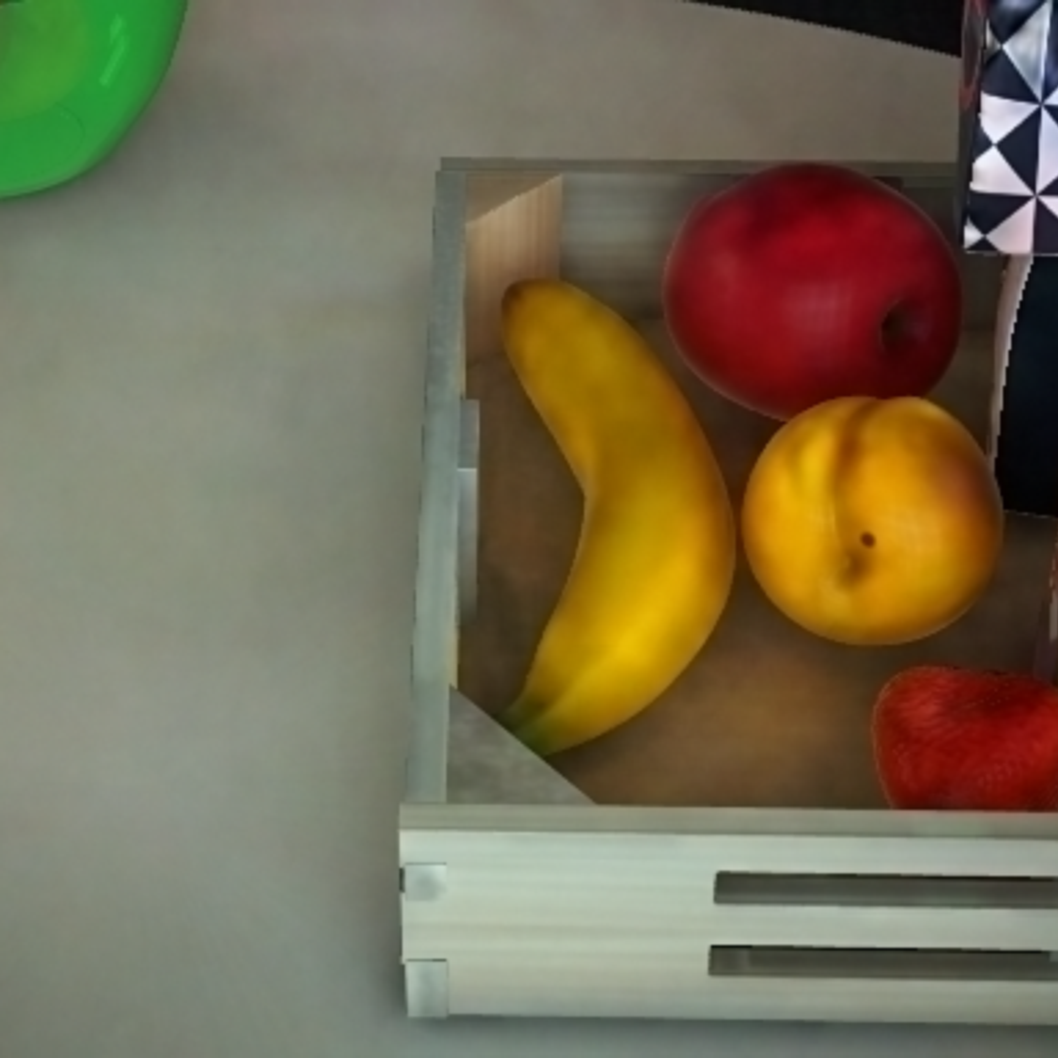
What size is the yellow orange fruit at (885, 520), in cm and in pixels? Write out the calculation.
Real size: about 6.2 cm
Opposite edges: (741, 520), (1002, 520)
Apparent size = 1002 - 741 = 261 px
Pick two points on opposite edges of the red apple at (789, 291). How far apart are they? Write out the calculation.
Real size: about 7.9 cm
Opposite edges: (664, 312), (958, 264)
Apparent size = sqrt((958 - 664)^2 + (312 - 264)^2) = 298 px
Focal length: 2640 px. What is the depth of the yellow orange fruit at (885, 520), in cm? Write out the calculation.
Depth = focal length * real size / apparent size = 2640 * 6.2 / 261 = 62.7 cm
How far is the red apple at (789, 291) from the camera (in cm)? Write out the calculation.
Depth = focal length * real size / apparent size = 2640 * 7.9 / 298 = 70.0 cm
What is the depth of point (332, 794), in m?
0.619
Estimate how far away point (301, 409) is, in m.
0.750
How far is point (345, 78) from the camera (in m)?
0.917
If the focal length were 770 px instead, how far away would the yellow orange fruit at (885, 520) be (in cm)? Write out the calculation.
Depth = focal length * real size / apparent size = 770 * 6.2 / 261 = 18.3 cm
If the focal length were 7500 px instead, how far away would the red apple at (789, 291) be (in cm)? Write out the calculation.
Depth = focal length * real size / apparent size = 7500 * 7.9 / 298 = 198.8 cm
